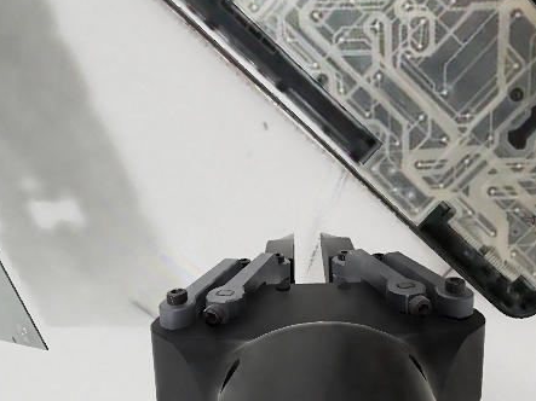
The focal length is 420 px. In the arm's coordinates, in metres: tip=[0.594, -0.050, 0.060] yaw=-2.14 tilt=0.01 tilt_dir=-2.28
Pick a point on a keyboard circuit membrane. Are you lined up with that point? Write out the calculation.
Keyboard circuit membrane: pixel (426, 54)
Where the gripper would land: (305, 220)
Offset right in the image ≈ 0.072 m
Offset up in the image ≈ 0.097 m
Image right, in the arm's axes = (cos(yaw), sin(yaw)) = (cos(-2.14), sin(-2.14)) = (-0.539, -0.842)
Image up, in the arm's axes = (-sin(yaw), cos(yaw)) = (0.842, -0.539)
Move = offset right × image right + offset up × image up = 0.072 × (-0.539, -0.842) + 0.097 × (0.842, -0.539) = (0.043, -0.113) m
New position = tip + move = (0.594, -0.050) + (0.043, -0.113) = (0.637, -0.163) m
Distance to move = √(0.043² + (-0.113)²) = 0.121 m
Lined up (within 0.02 m)? 0.121 ≥ 0.02, so no
